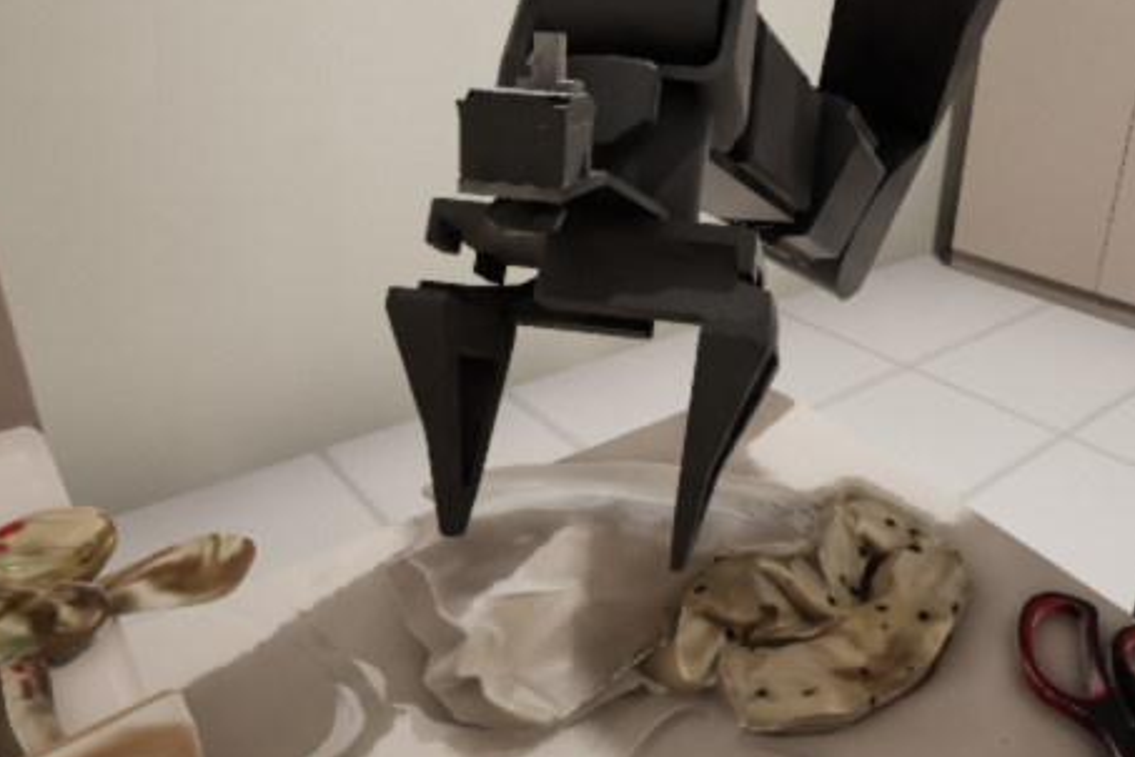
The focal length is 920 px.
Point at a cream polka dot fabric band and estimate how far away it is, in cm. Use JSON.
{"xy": [890, 565], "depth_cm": 45.6}
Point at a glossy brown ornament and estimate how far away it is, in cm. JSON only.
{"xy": [1, 622], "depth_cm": 23.8}
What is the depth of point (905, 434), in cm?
210.0
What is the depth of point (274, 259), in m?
1.772
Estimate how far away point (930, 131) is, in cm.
58.9
